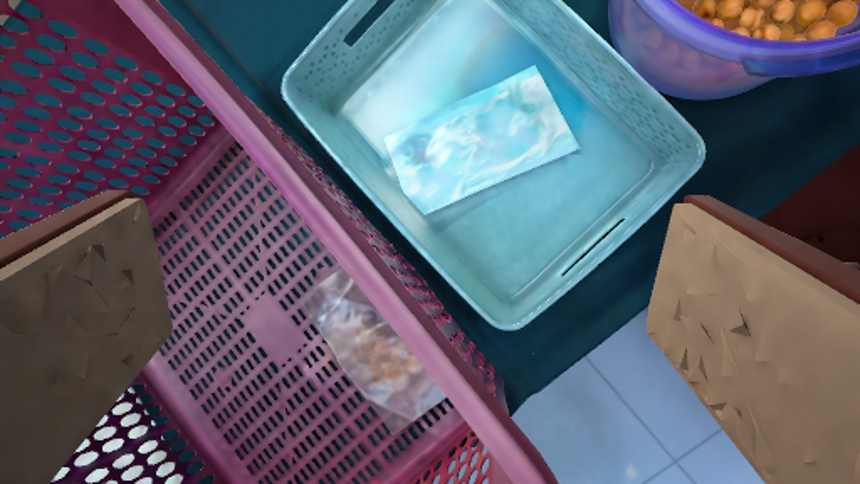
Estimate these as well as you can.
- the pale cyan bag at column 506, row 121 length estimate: 6.8 inches
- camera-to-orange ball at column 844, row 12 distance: 13.3 inches
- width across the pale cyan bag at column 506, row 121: 3.7 inches
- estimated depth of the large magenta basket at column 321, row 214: 9.1 inches
